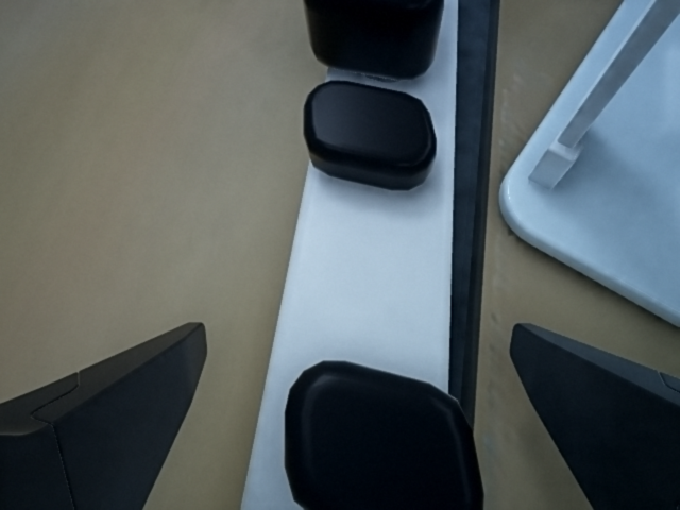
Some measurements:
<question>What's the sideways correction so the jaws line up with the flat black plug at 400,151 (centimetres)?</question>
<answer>right 1.3</answer>
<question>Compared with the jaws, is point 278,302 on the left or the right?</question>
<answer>left</answer>
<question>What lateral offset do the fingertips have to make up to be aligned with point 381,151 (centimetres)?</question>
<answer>right 0.7</answer>
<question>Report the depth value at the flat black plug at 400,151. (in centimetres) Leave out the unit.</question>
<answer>11.5</answer>
